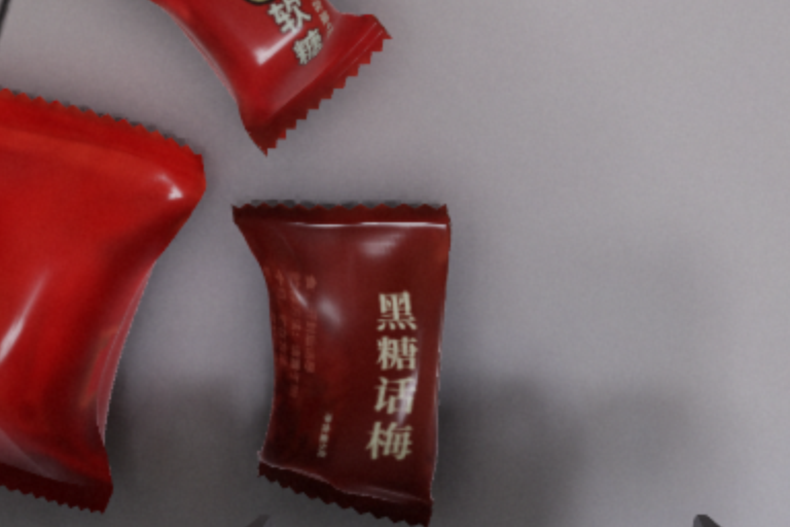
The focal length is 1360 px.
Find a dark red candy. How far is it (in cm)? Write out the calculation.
Location: (350, 301)
Opposite edges: (337, 503), (340, 205)
Apparent size = √((340 − 337)² + (503 − 205)²) = 298 px
Physical size ≈ 4.8 cm
Depth = focal length × physical size / apparent size = 1360 × 4.8 / 298 = 21.9 cm
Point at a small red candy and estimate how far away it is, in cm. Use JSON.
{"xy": [252, 1], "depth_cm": 18.9}
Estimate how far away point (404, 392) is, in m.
0.21
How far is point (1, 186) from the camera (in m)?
0.20
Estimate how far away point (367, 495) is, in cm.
21.6
